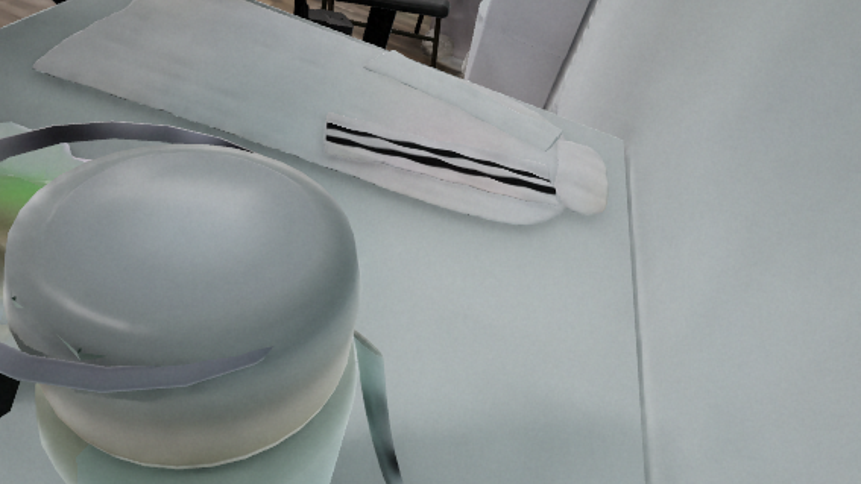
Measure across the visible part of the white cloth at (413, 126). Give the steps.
True size ~ 51.1 cm
Edges: (98, 20), (608, 192)
Size in the image = sqrt((608 - 98)**2 + (192 - 20)**2) = 538 px
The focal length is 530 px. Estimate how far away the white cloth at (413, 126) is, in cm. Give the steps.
Distance from the camera = focal length * true size / size in the image = 530 * 51.1 / 538 = 50.3 cm
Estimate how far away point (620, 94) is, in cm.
85.3
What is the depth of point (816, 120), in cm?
32.5
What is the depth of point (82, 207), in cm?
10.3
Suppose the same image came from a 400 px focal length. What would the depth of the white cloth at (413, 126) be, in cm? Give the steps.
Distance from the camera = focal length * true size / size in the image = 400 * 51.1 / 538 = 38.0 cm
